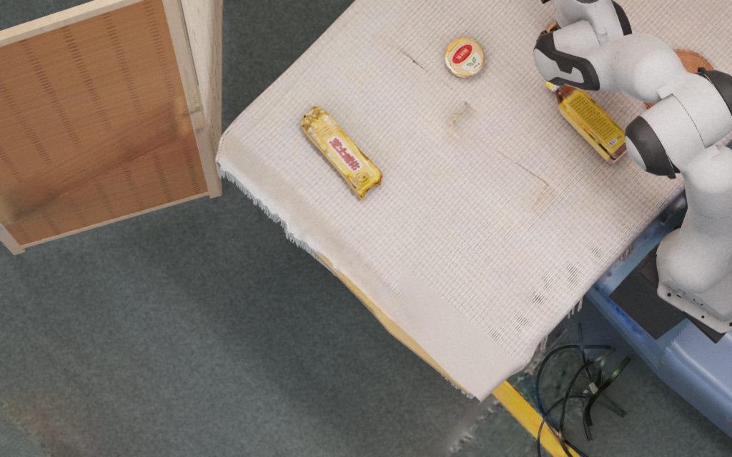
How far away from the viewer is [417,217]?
4.144 meters

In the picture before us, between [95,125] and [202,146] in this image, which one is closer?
[95,125]

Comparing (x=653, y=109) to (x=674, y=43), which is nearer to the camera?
(x=653, y=109)

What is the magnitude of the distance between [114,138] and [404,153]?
1.875ft

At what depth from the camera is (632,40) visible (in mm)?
3624

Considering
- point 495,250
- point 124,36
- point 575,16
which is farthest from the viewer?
point 495,250

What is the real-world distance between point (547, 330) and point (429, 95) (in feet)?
1.712

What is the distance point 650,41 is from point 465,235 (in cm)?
70.4

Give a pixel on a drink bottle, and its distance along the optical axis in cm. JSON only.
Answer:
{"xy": [582, 116], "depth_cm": 412.8}

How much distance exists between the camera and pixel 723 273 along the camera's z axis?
3.757 meters

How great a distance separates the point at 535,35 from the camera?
4215mm

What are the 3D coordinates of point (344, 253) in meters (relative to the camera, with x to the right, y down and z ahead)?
(-0.043, 0.050, 4.128)

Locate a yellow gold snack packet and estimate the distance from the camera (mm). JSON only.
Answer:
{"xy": [330, 143], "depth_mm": 4124}

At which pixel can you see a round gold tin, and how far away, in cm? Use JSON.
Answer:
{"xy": [456, 59], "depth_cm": 417.8}

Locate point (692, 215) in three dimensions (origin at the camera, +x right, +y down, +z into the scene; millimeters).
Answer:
(567, -23, 3659)

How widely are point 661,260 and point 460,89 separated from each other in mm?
524

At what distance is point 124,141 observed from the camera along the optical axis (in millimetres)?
4121

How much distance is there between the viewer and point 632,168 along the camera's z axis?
417.3cm

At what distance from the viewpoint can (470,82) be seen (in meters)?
4.194

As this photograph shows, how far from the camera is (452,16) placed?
4217 millimetres
